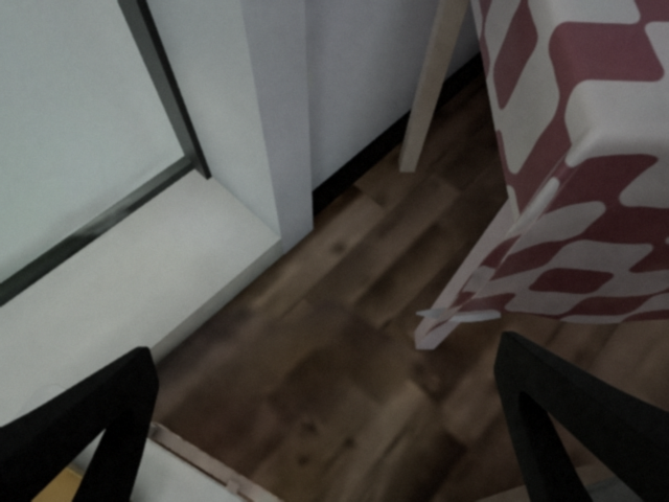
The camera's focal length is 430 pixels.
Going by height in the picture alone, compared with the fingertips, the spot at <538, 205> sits higher.
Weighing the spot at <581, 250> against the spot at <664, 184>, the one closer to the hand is the spot at <664, 184>.
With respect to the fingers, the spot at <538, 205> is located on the right.
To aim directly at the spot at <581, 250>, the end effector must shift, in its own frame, down.
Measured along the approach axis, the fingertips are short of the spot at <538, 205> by 0.217 m.
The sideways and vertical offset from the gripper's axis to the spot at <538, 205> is 0.161 m to the right and 0.054 m down.
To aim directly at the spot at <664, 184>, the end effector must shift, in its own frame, down.
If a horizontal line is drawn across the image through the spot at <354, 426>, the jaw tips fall above it.
